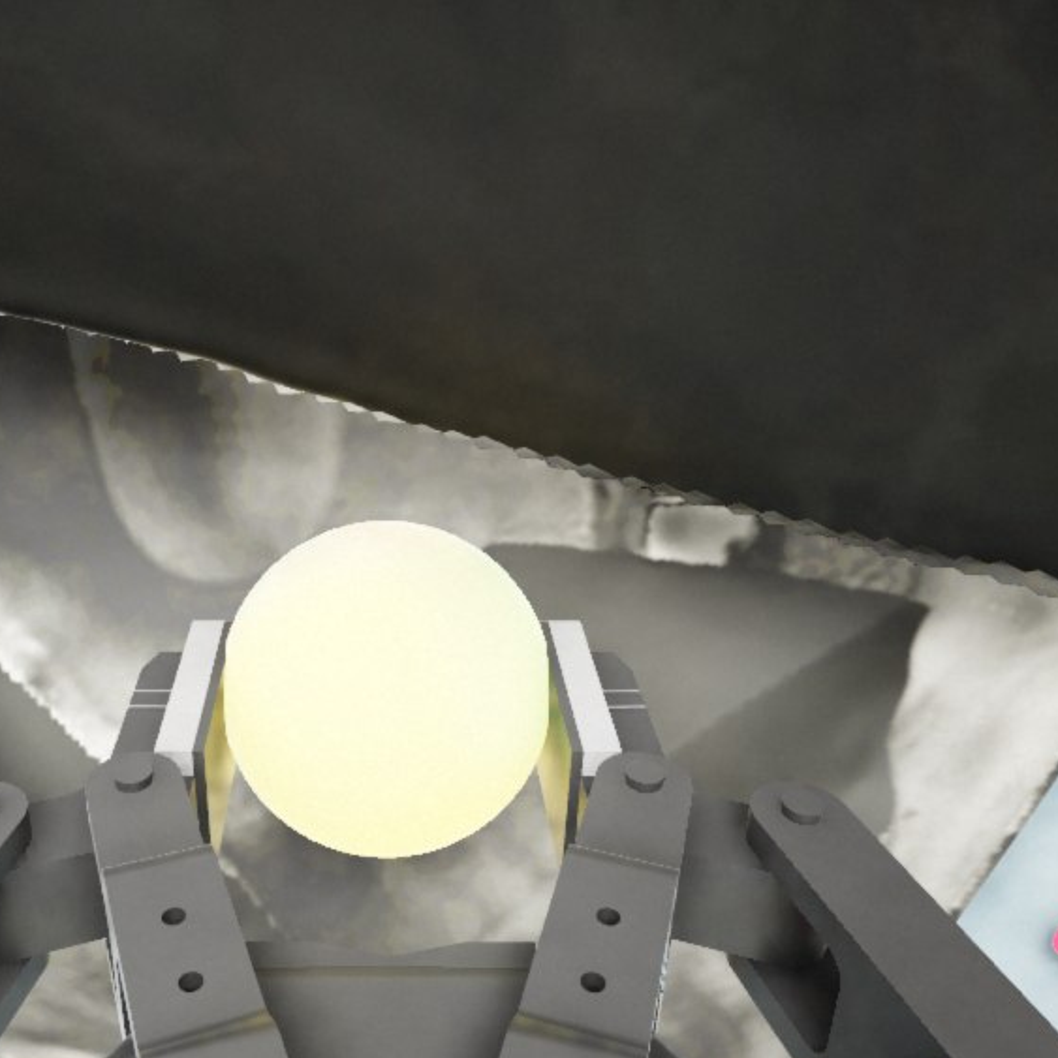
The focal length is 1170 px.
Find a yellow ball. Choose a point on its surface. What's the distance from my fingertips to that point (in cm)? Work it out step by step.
Where the fingertips would meet: pixel (386, 683), depth ≈ 18.9 cm
Yellow ball: pixel (326, 715), depth ≈ 15.9 cm
Forward = object depth − fingertip depth = 15.9 − 18.9 = -3.0 cm
Right of the fingertips ≈ -0.8 cm
Down from the fingertips ≈ 0.0 cm
Total distance = √(forward² + right² + down²) = √((-3.0)² + (-0.8)² + 0.0²) = 3.1 cm
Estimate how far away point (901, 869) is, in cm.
13.3
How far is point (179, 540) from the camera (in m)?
0.26
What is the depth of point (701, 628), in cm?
26.1
